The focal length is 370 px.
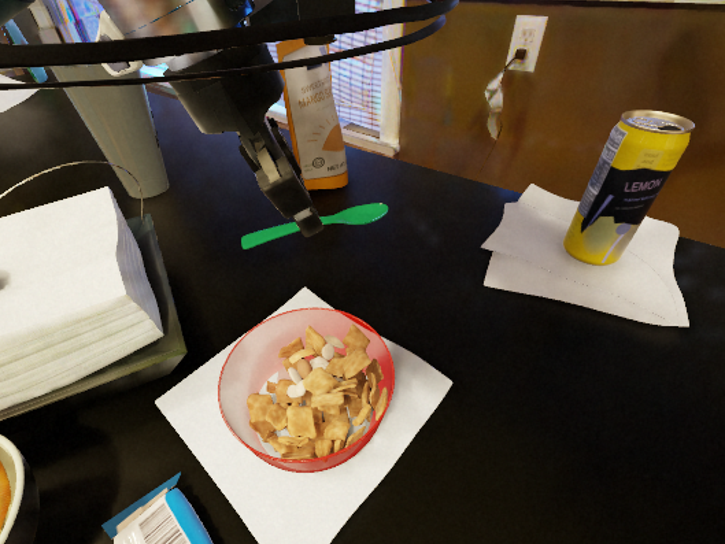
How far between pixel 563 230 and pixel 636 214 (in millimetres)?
99

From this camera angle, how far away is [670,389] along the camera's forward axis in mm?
298

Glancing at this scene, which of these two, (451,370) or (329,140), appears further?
(329,140)

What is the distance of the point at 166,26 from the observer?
8.39 inches

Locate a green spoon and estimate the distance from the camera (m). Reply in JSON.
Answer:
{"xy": [374, 214], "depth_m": 0.399}

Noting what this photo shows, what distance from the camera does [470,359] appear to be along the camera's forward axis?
1.040ft

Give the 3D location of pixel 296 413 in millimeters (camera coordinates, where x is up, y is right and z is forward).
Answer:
(-94, -45, 246)

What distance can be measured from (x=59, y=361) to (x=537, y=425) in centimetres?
34.2

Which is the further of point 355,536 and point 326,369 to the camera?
point 326,369

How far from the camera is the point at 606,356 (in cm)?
32.0

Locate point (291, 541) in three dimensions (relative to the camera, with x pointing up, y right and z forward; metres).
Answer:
(-0.156, -0.042, 0.213)

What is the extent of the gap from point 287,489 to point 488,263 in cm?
29.5

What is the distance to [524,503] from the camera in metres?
0.237

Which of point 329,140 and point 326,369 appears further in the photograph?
point 329,140

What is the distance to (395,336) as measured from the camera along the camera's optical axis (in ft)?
1.099

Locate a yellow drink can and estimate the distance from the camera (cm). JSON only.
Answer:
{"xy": [599, 222], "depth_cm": 36.7}

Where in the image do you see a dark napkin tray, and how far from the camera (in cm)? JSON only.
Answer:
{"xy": [126, 376], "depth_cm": 25.6}

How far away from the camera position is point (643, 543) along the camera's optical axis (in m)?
0.223

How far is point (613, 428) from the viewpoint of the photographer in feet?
0.899
